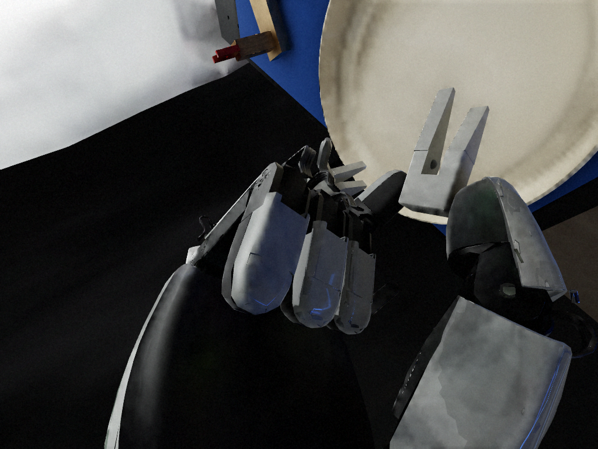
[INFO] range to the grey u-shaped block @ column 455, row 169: 10 cm.
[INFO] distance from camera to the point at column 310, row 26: 23 cm.
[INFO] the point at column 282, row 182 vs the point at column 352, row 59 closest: The point at column 282, row 182.
